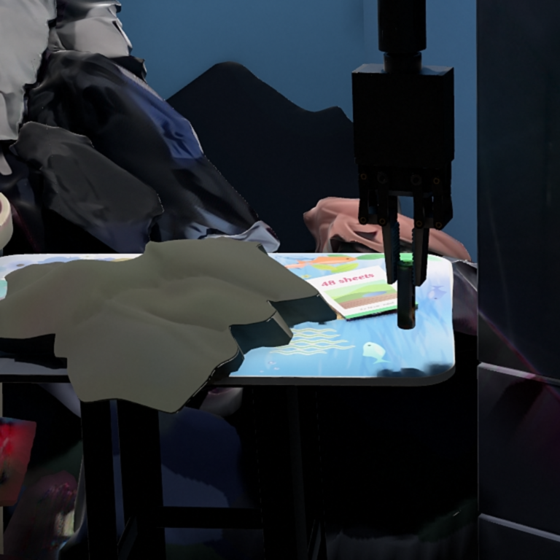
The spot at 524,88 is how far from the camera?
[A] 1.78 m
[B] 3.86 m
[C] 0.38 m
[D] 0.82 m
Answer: A
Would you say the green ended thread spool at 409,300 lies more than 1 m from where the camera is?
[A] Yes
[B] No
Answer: A
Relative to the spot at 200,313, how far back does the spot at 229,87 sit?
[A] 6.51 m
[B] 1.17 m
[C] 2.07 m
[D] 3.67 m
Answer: B
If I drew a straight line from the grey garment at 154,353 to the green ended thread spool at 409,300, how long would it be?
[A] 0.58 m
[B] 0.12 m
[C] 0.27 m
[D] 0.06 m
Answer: C
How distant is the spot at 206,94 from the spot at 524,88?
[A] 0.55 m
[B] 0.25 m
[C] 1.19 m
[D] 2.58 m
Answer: C
